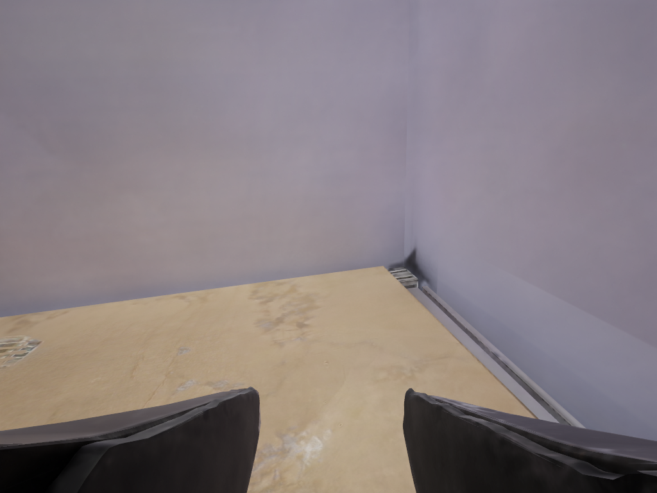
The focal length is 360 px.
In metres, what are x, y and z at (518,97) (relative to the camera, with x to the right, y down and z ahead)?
(0.208, -0.163, 0.392)

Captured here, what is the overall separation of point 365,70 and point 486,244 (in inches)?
13.53

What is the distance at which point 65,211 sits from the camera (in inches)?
22.16

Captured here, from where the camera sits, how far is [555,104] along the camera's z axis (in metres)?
0.350

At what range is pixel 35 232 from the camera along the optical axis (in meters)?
0.563

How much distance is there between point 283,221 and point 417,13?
0.394 m

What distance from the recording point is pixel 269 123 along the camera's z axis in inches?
23.12

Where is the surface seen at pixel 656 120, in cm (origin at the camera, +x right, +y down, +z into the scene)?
(24.7, -9.5, 27.1)

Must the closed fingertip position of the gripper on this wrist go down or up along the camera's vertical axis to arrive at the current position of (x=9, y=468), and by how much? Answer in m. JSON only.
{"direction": "up", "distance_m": 0.020}

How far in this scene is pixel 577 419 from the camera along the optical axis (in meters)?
0.384

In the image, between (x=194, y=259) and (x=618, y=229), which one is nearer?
(x=618, y=229)

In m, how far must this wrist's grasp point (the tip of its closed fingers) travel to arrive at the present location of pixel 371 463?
0.250

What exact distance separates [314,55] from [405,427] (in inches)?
23.39

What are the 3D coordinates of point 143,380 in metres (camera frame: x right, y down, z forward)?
(-0.208, 0.151, 0.403)

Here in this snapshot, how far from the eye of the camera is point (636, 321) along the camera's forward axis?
0.308 metres

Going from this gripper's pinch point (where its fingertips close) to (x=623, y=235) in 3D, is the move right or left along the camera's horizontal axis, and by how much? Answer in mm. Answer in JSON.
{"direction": "right", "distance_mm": 251}

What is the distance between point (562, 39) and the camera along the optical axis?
334 millimetres

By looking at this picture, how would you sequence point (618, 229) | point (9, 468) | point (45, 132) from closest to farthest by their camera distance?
point (9, 468) < point (618, 229) < point (45, 132)

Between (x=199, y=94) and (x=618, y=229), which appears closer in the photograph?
(x=618, y=229)

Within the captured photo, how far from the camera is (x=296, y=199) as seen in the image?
63.6 cm

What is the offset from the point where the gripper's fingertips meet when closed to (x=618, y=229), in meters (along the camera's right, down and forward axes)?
(0.250, -0.049, 0.218)

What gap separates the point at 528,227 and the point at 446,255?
0.578 feet

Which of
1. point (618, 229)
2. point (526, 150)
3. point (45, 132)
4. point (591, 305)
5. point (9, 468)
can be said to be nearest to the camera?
point (9, 468)

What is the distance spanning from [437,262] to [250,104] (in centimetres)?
40.0

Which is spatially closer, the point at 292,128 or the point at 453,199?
the point at 453,199

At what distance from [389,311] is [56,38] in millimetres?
598

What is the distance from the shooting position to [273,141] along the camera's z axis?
597 millimetres
